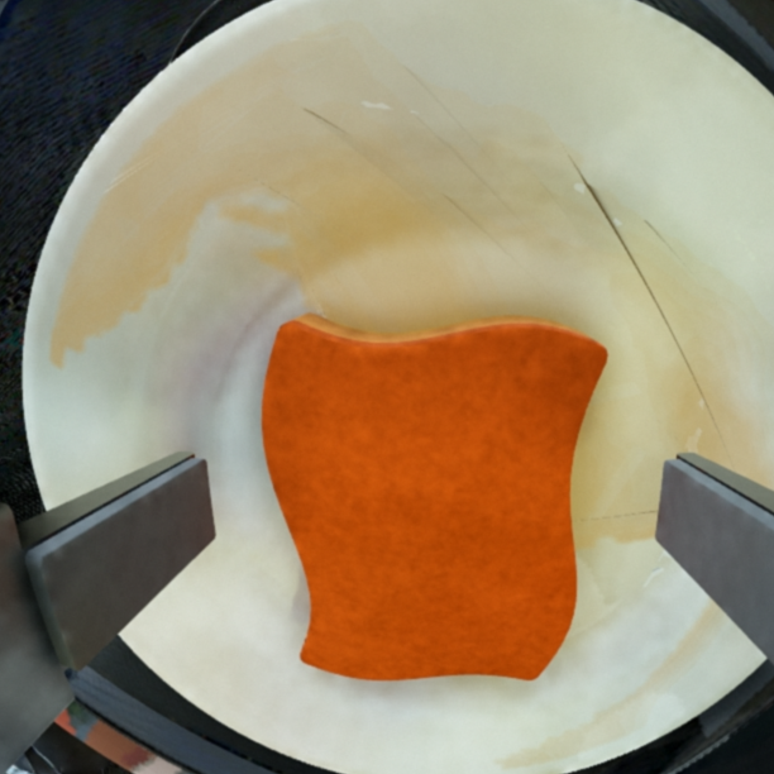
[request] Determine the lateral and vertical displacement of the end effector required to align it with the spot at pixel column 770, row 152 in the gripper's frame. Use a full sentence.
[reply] Lining up the fingers on the spot at pixel column 770, row 152 means moving them 8 centimeters right and 8 centimeters up.
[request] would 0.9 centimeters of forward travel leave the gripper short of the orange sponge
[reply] Yes
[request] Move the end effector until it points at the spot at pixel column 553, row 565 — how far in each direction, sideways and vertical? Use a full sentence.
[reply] The alignment correction needed for the spot at pixel column 553, row 565 in the tool frame is 3 centimeters right and 3 centimeters down.
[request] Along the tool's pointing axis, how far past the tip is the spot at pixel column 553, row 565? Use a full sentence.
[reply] Along where the gripper points, the separation between its tips and the spot at pixel column 553, row 565 is 2 centimeters.
